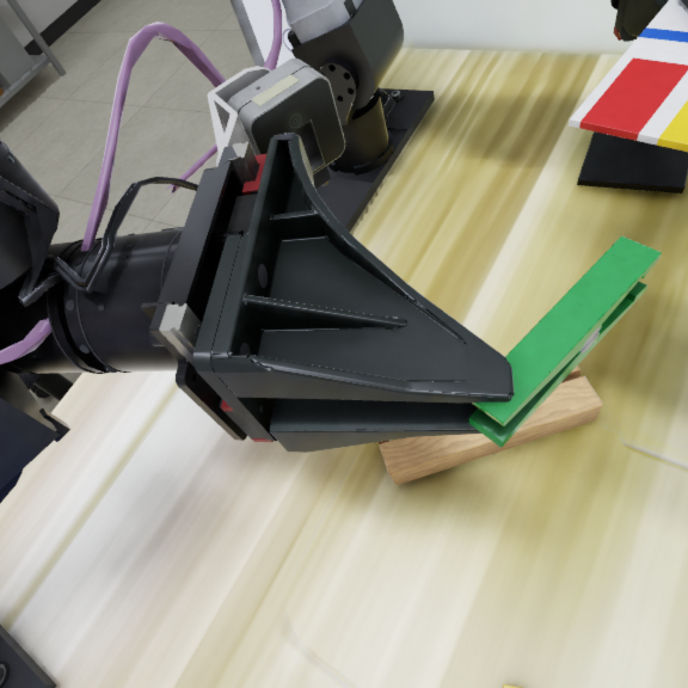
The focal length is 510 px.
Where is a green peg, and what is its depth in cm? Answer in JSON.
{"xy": [546, 358], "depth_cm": 14.1}
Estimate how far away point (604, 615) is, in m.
0.280
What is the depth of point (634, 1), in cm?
22.2
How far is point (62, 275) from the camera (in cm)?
18.3
